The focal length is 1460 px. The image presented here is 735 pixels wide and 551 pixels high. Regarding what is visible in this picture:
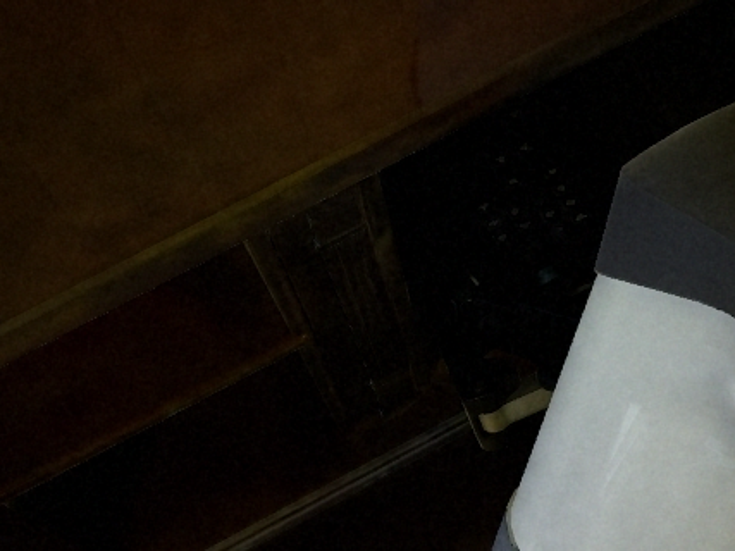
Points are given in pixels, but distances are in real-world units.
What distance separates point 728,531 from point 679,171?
73 mm

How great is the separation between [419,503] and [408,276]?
0.335 feet

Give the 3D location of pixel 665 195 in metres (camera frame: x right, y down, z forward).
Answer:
(0.060, -0.016, 0.293)

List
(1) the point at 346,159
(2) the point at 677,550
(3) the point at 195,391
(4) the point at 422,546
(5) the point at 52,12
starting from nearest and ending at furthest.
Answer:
(2) the point at 677,550, (1) the point at 346,159, (5) the point at 52,12, (3) the point at 195,391, (4) the point at 422,546

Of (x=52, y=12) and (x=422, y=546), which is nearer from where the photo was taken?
(x=52, y=12)

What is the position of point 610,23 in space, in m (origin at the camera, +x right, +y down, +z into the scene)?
(0.069, -0.071, 0.412)

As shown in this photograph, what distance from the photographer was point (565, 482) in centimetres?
31.5

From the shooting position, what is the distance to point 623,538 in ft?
0.987

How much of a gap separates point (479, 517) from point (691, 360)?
34.8 centimetres

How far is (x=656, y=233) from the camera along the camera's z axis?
293 mm

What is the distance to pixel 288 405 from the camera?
2.115ft

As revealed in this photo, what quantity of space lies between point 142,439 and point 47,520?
10.5 centimetres

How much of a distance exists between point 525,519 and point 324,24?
165 millimetres

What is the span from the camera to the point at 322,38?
42.0cm

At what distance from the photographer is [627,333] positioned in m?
0.302

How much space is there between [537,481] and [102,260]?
143mm

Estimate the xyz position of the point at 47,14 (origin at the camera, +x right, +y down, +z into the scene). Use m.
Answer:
(-0.095, -0.078, 0.435)

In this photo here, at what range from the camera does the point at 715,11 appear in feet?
1.902

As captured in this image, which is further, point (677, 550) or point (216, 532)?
point (216, 532)

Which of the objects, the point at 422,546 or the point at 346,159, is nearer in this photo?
the point at 346,159

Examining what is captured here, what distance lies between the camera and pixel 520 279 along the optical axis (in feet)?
1.955

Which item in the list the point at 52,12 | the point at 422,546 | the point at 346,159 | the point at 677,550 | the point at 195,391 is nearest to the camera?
the point at 677,550

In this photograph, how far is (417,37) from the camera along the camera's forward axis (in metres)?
0.416
